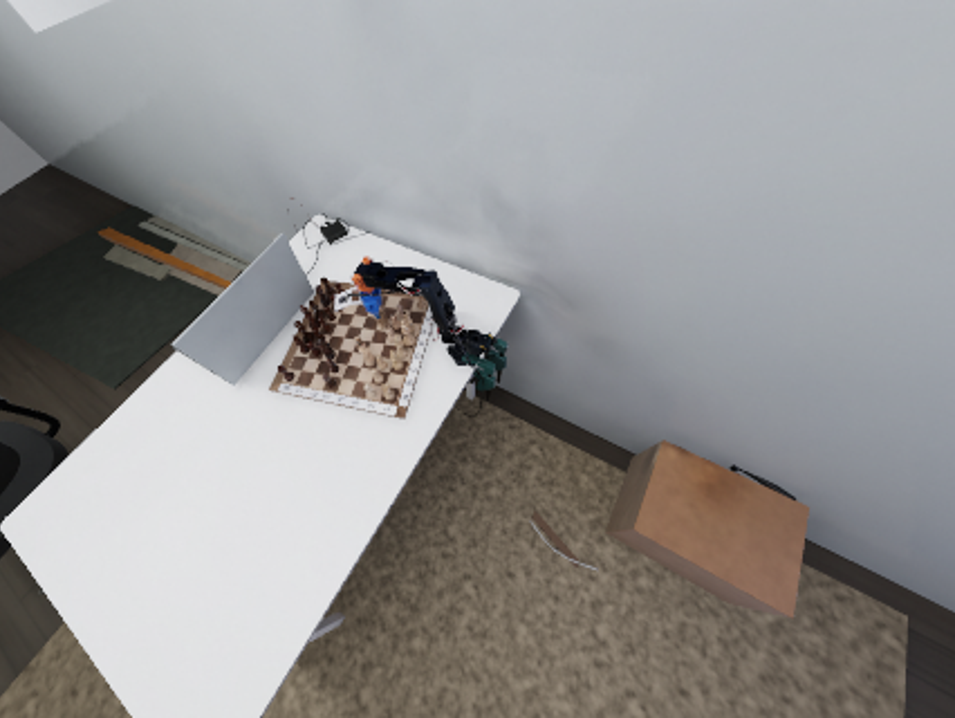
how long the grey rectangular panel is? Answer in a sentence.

Measured end to end, the grey rectangular panel is approximately 13.8in.

